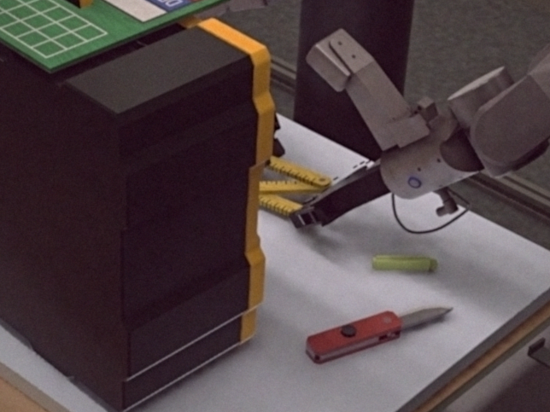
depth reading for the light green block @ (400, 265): 1.49 m
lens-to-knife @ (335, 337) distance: 1.38 m
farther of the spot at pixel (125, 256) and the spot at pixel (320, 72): the spot at pixel (320, 72)
